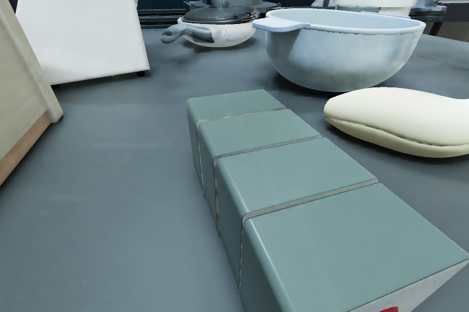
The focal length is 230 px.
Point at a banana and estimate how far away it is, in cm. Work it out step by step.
Position in the image: (397, 121)
Opposite edges: (410, 154), (419, 90)
Span in pixels = sqrt((419 - 410)**2 + (154 - 90)**2) = 65 px
Physical span ~ 3.2 cm
Depth = focal length * physical span / span in pixels = 230 * 3.2 / 65 = 11.3 cm
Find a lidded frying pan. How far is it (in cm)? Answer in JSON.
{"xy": [192, 31], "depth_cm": 28.0}
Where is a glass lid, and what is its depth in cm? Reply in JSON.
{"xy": [232, 15], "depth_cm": 30.7}
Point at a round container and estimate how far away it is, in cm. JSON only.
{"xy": [358, 41], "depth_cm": 15.3}
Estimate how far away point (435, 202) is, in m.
0.103
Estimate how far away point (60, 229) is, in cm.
9.1
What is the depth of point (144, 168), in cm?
12.1
